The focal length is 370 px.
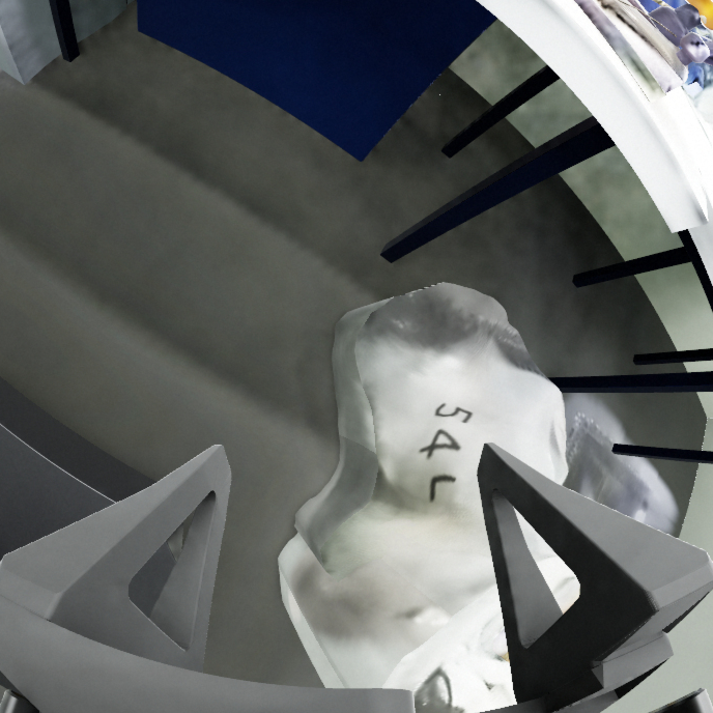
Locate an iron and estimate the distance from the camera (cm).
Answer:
[660, 61], 17.9 cm

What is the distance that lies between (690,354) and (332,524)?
1656 millimetres

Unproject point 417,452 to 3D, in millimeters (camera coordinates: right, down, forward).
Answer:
(111, 176, 662)

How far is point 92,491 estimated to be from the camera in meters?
0.450

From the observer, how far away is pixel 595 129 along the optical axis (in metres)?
0.358

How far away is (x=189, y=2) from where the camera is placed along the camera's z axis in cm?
56.3

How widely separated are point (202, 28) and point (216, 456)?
1093 mm

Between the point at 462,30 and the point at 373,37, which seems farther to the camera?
the point at 373,37

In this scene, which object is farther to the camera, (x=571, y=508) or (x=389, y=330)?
(x=389, y=330)

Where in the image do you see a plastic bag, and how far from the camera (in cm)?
(397, 457), 69.7 cm

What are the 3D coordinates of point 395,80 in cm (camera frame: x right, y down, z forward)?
(8.2, -58.9, 64.2)

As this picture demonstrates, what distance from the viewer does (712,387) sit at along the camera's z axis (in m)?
0.629

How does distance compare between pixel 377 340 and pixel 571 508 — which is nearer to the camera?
pixel 571 508

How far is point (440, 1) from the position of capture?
0.427 meters

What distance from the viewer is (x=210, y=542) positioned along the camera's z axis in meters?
0.093

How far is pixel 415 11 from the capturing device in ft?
1.534

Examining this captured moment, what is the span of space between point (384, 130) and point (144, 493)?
936 millimetres

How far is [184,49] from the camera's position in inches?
28.64

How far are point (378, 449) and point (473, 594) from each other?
1.125ft
